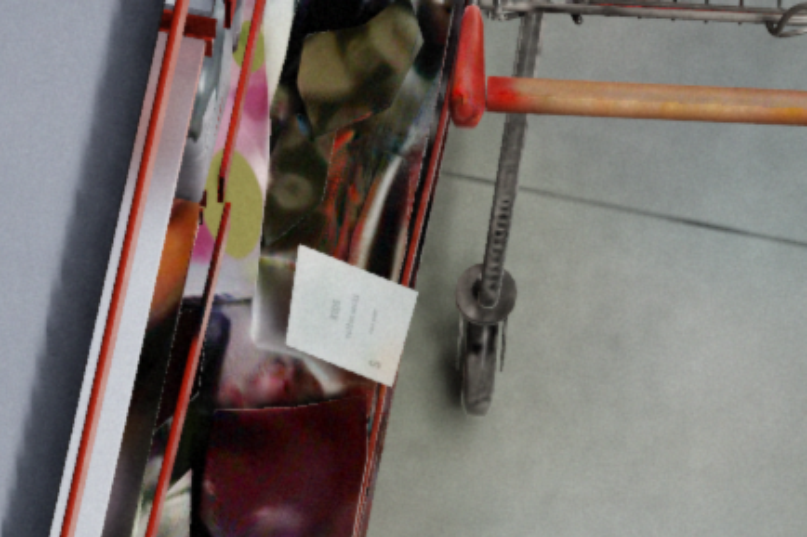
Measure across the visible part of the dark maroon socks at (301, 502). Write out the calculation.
Real span: about 11.2 cm
Edge pixels: (197, 513), (360, 496)
Span in the image = sqrt((360 - 197)^2 + (513 - 496)^2) = 164 px
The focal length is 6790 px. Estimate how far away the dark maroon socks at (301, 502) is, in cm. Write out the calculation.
Depth = focal length * real span / span in the image = 6790 * 11.2 / 164 = 463.7 cm
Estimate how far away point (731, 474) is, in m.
5.328
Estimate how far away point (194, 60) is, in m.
3.971
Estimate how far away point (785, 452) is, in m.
5.331
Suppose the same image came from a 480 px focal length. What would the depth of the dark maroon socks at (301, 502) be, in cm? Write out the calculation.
Depth = focal length * real span / span in the image = 480 * 11.2 / 164 = 32.8 cm
